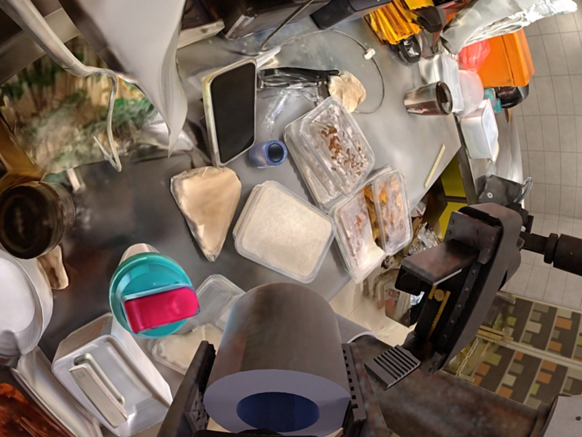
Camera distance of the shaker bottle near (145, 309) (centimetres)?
The shaker bottle near (145, 309) sits about 22.5cm away.
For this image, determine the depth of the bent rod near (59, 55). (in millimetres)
The depth is 36mm.
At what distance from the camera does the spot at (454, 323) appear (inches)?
The camera is 7.0in from the spot at (454, 323).
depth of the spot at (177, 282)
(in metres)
The spot at (177, 282) sits about 0.254m away.
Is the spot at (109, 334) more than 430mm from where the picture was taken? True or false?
false
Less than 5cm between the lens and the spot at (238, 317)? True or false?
false
